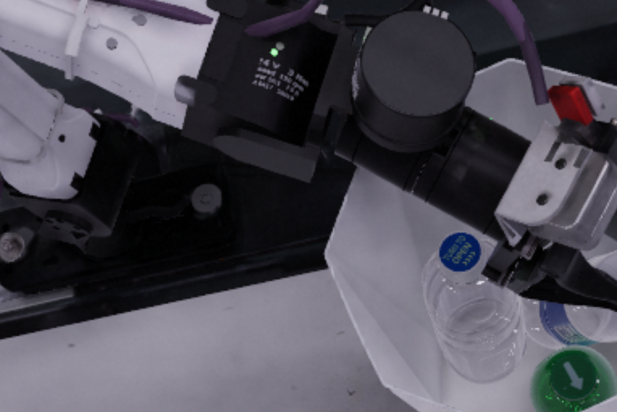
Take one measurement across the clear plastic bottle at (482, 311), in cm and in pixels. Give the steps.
Actual size ≈ 6.1 cm
Endpoints: (434, 328), (519, 299)
Apparent size = √((519 - 434)² + (328 - 299)²) = 90 px
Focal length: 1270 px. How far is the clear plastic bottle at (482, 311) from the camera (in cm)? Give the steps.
Distance from the camera = focal length · actual size / apparent size = 1270 · 6.1 / 90 = 86.1 cm
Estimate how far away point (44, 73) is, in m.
1.128
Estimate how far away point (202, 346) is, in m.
1.033
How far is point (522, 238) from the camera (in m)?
0.652
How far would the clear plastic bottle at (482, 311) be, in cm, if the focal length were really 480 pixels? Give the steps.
Distance from the camera = focal length · actual size / apparent size = 480 · 6.1 / 90 = 32.5 cm
